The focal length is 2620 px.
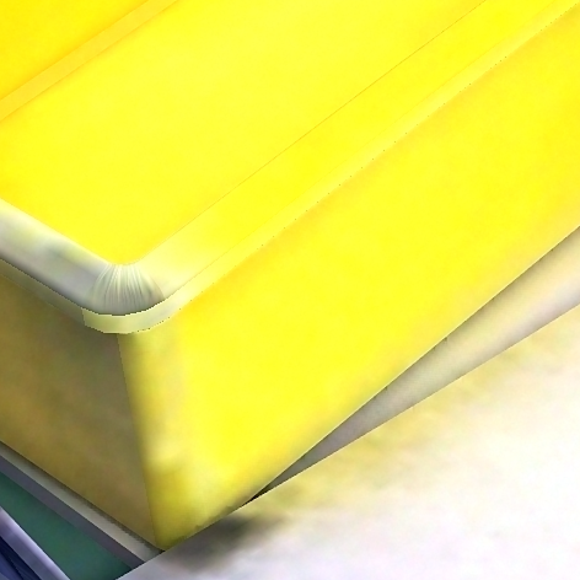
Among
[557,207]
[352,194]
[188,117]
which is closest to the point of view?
[352,194]

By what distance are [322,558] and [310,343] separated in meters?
0.033

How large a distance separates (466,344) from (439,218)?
0.026 metres

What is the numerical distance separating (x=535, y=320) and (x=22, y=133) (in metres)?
0.100

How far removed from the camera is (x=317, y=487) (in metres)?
0.380

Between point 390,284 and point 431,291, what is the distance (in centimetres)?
1.2

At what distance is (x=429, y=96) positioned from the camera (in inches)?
14.52

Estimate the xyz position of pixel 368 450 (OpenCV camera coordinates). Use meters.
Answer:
(0.011, 0.023, 0.385)

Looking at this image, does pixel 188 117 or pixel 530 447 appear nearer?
pixel 530 447

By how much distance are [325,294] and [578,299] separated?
0.053 m

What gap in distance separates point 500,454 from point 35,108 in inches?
4.84

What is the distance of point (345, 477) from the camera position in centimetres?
38.1

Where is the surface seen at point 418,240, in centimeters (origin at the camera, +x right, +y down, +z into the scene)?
(1.9, -0.7, 39.3)

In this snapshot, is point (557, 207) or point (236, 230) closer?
point (236, 230)

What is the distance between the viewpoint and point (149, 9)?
47.7 centimetres

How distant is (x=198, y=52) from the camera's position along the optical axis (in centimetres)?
46.8

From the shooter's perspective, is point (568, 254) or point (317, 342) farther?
point (568, 254)

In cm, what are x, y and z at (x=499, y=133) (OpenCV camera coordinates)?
(3.2, -2.4, 39.7)

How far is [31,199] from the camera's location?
0.443m

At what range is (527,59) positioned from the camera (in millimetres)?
395

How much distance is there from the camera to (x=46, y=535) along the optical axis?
1.300 ft

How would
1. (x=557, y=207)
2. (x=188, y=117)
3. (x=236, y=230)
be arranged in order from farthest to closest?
(x=188, y=117) > (x=557, y=207) > (x=236, y=230)

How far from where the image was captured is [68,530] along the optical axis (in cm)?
39.6
